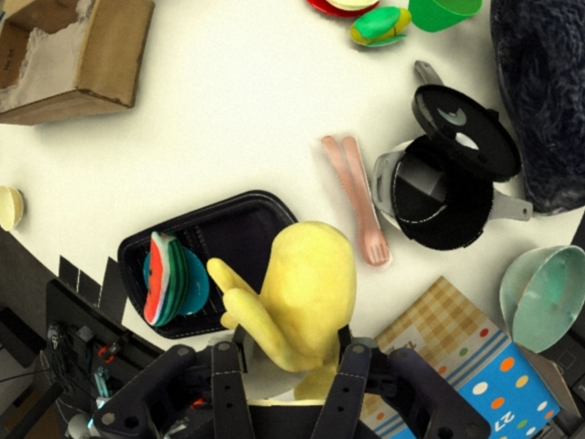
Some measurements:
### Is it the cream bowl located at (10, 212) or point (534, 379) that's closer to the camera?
Point (534, 379)

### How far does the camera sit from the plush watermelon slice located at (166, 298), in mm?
295 millimetres

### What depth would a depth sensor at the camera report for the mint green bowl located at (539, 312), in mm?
303 millimetres

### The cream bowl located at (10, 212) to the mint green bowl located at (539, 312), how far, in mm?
936 millimetres

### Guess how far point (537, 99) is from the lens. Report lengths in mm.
180 millimetres

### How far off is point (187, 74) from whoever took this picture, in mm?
299 millimetres

